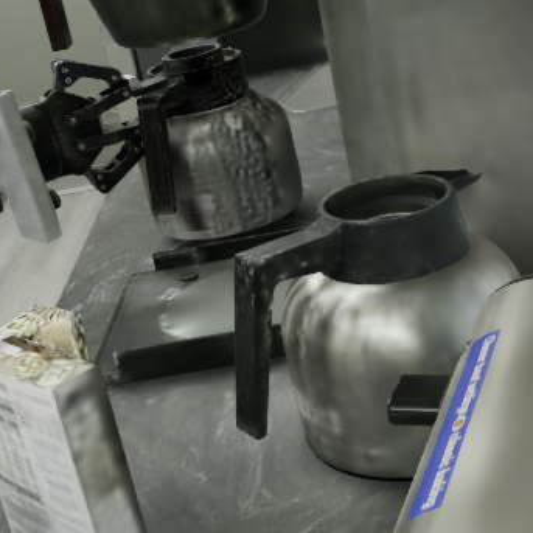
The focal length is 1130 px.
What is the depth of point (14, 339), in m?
0.612
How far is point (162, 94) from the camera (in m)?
1.076
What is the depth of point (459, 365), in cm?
47.9
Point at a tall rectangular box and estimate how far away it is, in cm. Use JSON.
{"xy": [56, 474], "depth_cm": 57.7}
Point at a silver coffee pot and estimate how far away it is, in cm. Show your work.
Pixel: (216, 167)
Opposite edges: (196, 70), (234, 234)
Span in pixels = √((234 − 196)² + (234 − 70)²) = 168 px
Physical span ≈ 16.7 cm
Distance from the camera = focal length × physical span / span in pixels = 1130 × 16.7 / 168 = 112.3 cm
